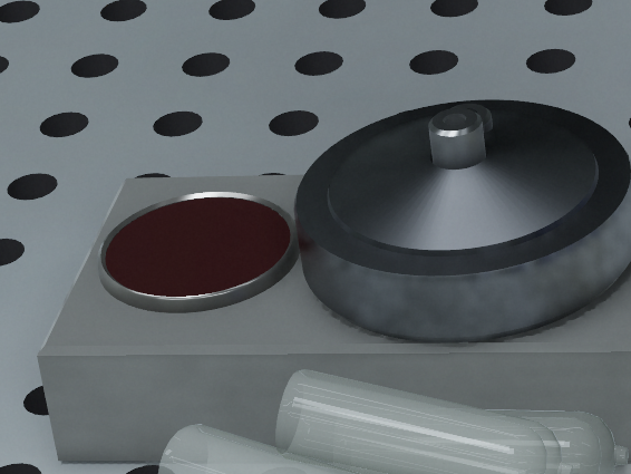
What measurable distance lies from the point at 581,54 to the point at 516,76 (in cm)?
1.5

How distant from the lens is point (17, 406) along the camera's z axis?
0.624 metres

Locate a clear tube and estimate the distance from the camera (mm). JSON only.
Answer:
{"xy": [464, 433], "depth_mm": 561}

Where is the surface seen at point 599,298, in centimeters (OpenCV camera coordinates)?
(4.8, 1.0, 58.5)

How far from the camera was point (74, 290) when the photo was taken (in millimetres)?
609

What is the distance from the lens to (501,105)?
2.022ft

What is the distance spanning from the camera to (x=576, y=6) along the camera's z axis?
73.3 cm

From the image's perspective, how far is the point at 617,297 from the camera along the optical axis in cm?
58.5

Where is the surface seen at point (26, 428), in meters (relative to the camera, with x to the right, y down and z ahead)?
(-0.052, 0.034, 0.618)

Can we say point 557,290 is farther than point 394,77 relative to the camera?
No

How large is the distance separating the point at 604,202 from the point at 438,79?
128 millimetres

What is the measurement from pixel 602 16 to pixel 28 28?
126 mm

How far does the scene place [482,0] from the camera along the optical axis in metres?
0.734

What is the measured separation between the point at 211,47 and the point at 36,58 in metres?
0.038

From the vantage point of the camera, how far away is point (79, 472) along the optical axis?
60.4 cm

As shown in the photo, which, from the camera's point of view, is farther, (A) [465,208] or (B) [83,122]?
(B) [83,122]

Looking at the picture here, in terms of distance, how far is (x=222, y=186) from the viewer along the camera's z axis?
0.633m

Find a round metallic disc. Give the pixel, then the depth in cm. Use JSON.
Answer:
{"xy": [479, 257], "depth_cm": 57.4}

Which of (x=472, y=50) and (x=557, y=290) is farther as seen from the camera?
(x=472, y=50)
